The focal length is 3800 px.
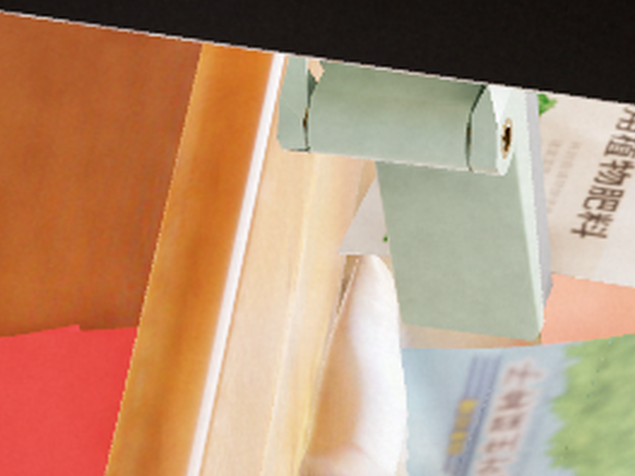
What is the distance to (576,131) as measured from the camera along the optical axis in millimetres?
627

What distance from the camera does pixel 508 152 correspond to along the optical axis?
1.780ft

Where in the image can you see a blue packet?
[547, 469]

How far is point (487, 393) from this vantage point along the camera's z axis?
0.784 m

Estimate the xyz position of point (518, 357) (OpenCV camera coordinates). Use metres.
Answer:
(0.042, 0.025, 0.789)

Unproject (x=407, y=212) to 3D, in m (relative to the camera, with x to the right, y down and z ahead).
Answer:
(0.014, -0.004, 0.581)

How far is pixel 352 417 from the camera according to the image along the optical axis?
30.10 inches

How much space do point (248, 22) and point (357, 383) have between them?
513mm

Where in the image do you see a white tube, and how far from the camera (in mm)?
(357,429), 761 mm

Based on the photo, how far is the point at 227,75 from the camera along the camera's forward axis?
0.681 metres

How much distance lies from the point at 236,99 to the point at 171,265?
0.043 m

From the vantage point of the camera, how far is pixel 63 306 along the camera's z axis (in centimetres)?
78.7

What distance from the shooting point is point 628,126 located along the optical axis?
0.628m

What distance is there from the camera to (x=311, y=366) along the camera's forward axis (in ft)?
2.528

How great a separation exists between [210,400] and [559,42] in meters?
0.375
